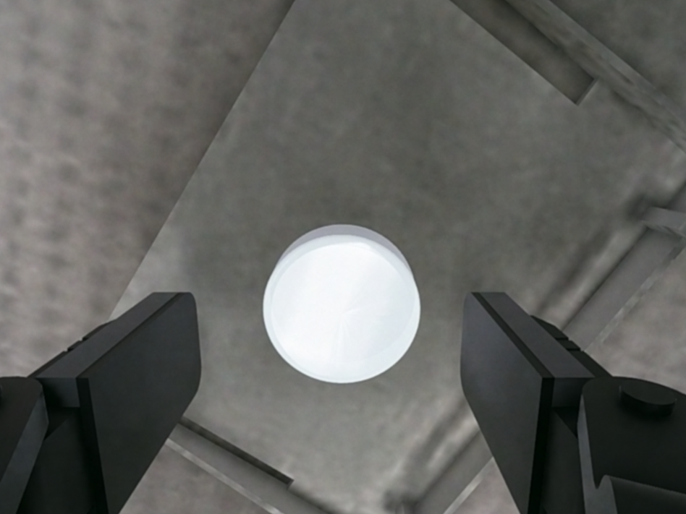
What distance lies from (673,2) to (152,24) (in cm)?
11.9

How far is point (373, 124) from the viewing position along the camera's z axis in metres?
0.107

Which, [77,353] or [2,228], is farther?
[2,228]

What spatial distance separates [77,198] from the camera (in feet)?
0.377

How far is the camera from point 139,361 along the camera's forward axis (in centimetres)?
6.9

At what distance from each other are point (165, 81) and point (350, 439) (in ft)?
0.343

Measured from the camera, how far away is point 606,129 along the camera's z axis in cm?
10.6

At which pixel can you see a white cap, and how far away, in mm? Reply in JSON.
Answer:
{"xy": [331, 311], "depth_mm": 105}

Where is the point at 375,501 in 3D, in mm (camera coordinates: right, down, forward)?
(9, 71, 132)

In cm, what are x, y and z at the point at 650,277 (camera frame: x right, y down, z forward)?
(7.1, 0.5, 10.3)

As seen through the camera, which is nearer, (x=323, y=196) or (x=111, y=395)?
(x=111, y=395)

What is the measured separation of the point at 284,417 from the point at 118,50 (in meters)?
0.101

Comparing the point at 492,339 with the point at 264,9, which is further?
the point at 264,9

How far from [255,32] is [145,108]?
32mm

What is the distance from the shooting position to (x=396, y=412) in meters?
0.125

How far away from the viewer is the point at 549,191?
110 millimetres

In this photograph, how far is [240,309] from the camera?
11.9cm

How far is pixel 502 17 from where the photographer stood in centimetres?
10.3
